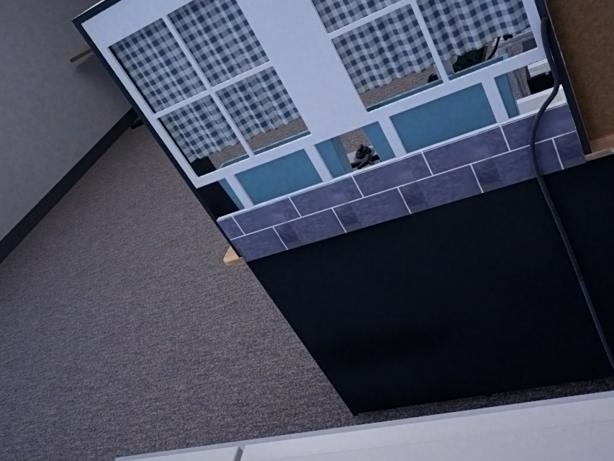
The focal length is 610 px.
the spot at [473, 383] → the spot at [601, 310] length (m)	0.32
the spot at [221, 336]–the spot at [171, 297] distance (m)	0.48
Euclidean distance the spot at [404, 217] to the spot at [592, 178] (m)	0.31
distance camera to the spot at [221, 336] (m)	2.04
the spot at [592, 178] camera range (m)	0.96
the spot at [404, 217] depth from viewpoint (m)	1.09
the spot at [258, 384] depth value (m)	1.75
